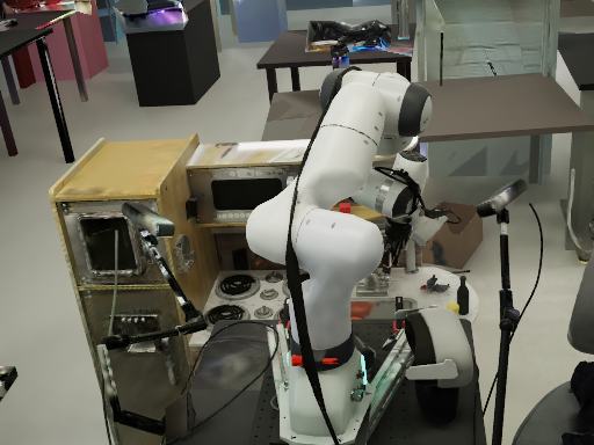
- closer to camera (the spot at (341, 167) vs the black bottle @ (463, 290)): The spot at (341, 167).
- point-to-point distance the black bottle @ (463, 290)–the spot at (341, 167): 0.84 metres.
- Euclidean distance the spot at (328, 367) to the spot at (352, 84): 0.51 metres.
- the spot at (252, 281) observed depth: 2.27 metres.
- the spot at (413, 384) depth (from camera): 1.55 metres.
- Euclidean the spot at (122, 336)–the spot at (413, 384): 0.59 metres.
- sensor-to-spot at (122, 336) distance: 1.46 metres.
